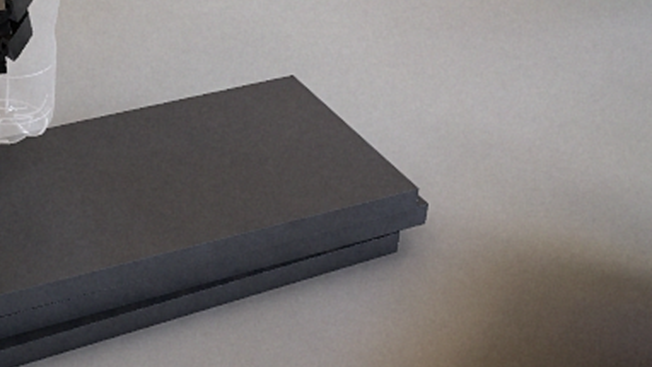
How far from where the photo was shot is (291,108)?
1.583 meters

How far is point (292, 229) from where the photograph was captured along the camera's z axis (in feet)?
4.804

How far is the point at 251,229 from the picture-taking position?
4.742 feet

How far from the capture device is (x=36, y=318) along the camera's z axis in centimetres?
137.9

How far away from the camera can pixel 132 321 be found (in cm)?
141.7

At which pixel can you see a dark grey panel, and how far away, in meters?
[53, 190], 1.458 meters

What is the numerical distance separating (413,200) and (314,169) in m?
0.071

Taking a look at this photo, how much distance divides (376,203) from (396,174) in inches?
1.44

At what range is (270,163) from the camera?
1.517 meters

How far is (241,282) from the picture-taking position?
145.8cm

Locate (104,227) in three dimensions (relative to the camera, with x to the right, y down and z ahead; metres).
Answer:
(-0.143, 0.029, 1.428)

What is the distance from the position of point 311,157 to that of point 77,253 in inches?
8.12

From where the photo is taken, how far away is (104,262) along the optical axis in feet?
4.577

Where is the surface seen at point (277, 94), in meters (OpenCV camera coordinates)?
(-0.035, -0.064, 1.597)

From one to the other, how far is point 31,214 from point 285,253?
17.3 cm
